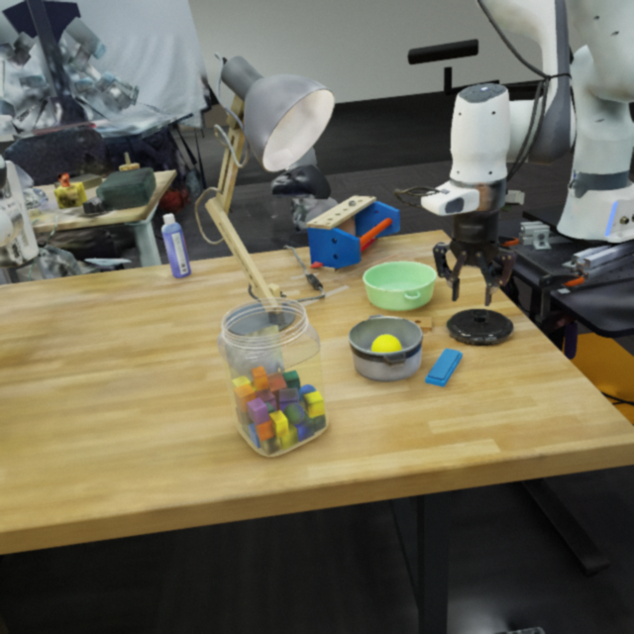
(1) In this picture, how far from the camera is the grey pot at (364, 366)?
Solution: Close to 33.9 inches.
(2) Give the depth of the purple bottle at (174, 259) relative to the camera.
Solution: Around 52.6 inches.
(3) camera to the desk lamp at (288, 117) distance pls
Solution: That's 34.0 inches.
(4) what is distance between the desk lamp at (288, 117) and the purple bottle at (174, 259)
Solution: Close to 23.5 inches.
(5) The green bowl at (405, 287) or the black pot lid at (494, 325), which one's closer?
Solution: The black pot lid, it seems.
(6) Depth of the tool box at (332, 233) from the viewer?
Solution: The tool box at (332, 233) sits about 49.2 inches away.
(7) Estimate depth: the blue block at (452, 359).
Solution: It's 34.6 inches away.
